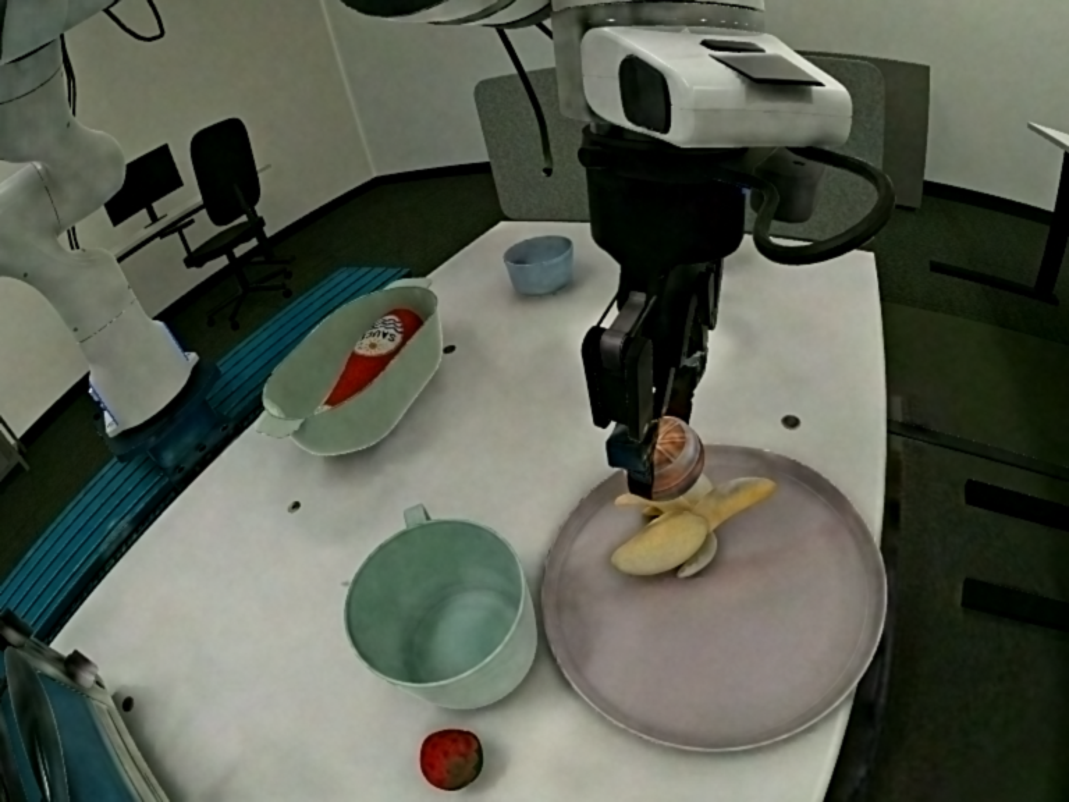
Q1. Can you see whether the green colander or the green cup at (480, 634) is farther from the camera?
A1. The green colander.

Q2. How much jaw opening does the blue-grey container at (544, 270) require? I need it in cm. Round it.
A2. 10 cm.

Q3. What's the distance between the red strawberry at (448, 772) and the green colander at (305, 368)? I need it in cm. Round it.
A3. 50 cm.

